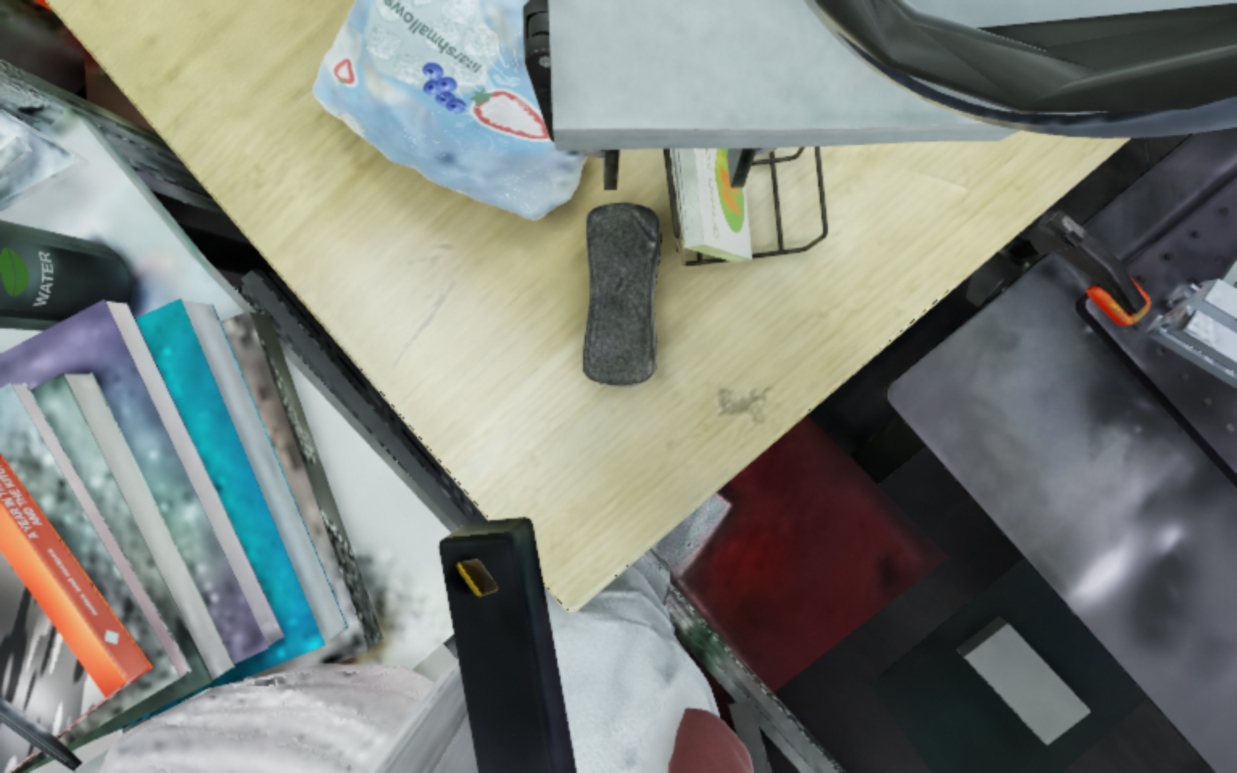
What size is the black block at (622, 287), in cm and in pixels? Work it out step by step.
Actual size ≈ 12.7 cm
Endpoints: (620, 386), (624, 203)
Size in pixels = √((624 − 620)² + (386 − 203)²) = 183 px
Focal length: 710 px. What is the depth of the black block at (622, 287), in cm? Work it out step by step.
Distance = focal length × actual size ÷ size in pixels = 710 × 12.7 ÷ 183 = 49.3 cm
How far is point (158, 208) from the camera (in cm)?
60.8
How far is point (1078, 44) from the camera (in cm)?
6.0
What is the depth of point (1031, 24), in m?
0.061
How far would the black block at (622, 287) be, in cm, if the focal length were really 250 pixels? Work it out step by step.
Distance = focal length × actual size ÷ size in pixels = 250 × 12.7 ÷ 183 = 17.3 cm
